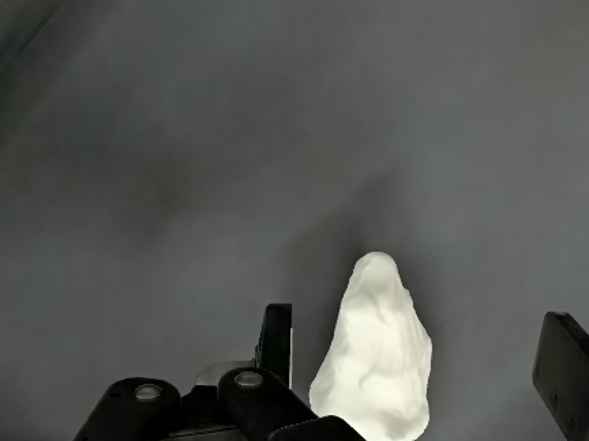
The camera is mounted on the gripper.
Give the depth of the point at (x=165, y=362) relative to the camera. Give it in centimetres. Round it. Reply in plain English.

23 centimetres from the camera.

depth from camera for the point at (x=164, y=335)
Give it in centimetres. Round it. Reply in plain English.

Its depth is about 23 centimetres.

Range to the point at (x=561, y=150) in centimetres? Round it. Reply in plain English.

21 centimetres or so.

